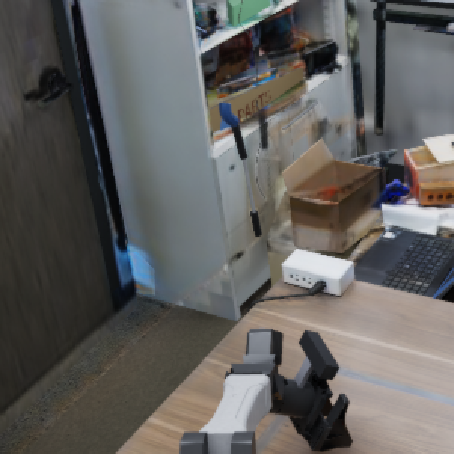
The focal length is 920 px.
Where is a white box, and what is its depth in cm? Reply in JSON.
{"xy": [306, 273], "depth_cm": 192.4}
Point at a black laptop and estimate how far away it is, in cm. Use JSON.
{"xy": [441, 273], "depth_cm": 216.2}
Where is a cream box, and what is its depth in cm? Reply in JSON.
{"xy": [451, 157], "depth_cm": 250.5}
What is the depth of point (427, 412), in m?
1.60
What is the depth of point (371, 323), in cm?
183.0
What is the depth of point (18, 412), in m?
2.90
